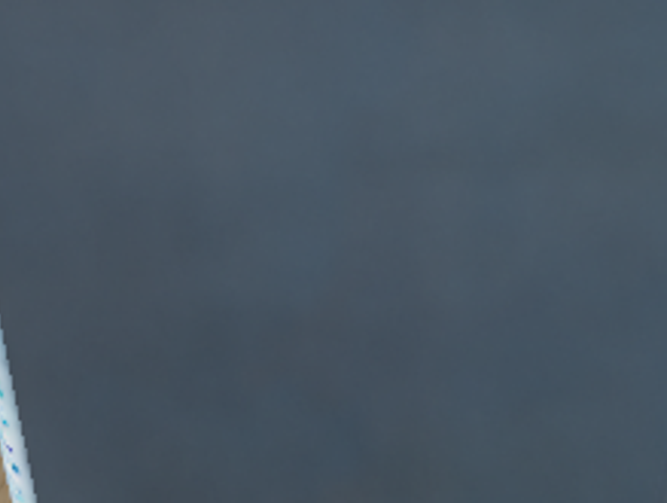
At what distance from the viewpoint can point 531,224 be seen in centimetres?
13.1

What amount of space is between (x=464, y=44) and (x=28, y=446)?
2.63 inches

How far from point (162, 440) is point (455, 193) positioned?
0.044 m

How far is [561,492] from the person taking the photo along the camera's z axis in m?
0.155

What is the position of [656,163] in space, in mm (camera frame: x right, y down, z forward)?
(30, -8, 127)

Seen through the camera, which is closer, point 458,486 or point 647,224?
point 647,224

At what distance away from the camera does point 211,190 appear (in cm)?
12.9

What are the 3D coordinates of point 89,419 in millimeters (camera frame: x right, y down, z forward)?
(-26, 18, 149)

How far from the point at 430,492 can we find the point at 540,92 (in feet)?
0.173

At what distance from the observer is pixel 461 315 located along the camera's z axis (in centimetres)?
13.9

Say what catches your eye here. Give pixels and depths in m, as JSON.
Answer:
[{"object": "blue phone back cover", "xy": [391, 156], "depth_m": 0.127}]

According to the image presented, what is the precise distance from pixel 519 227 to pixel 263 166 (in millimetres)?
25

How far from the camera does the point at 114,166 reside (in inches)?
5.03

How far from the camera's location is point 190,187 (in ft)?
0.424

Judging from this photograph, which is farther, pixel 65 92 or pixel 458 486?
pixel 458 486

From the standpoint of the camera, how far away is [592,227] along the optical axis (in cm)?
13.2

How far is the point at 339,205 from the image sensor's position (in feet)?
0.428
